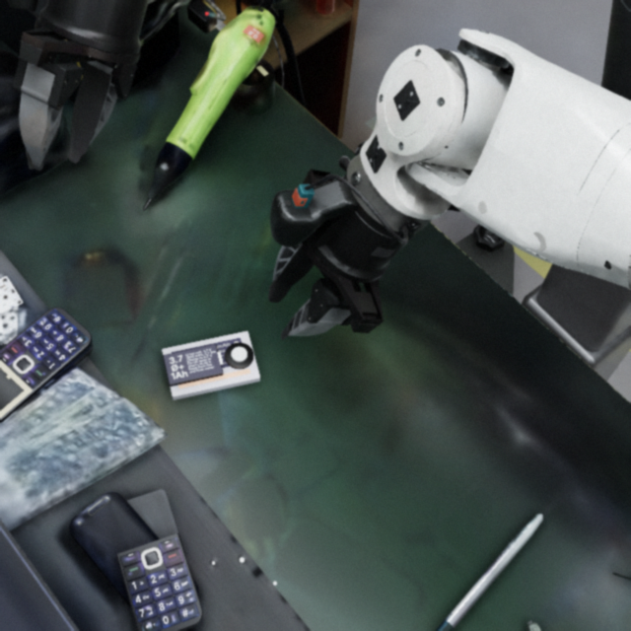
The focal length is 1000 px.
Operator: Compared to the bubble wrap bag seen at (63,431), how much farther from the lens is the green electric screwdriver seen at (236,47)? (in centimetres)
Robot: 17.1 centimetres
Operator: I'm checking: the keypad phone seen at (37,347) further than 200 centimetres from the camera? Answer yes or no.
Robot: no
Operator: The phone battery seen at (204,362) or point (253,102), farther from camera?
Robot: point (253,102)
Operator: Which is nearest the camera out of point (147,102) and point (294,412)?
Robot: point (294,412)
Operator: Give me the direct distance from the bubble wrap bag seen at (63,431) to the keypad phone seen at (37,347). (in centimetres)
Robot: 8.8 centimetres
Operator: Give me the depth of the flat white box seen at (213,385). (in centimetres)
Robot: 93.9 centimetres
Operator: What's the z-distance of point (426,346) from the camera? (in centimetres)
Robot: 98.2 centimetres
Operator: What is the depth value of point (82,48)? (in centimetres)
Robot: 72.8 centimetres
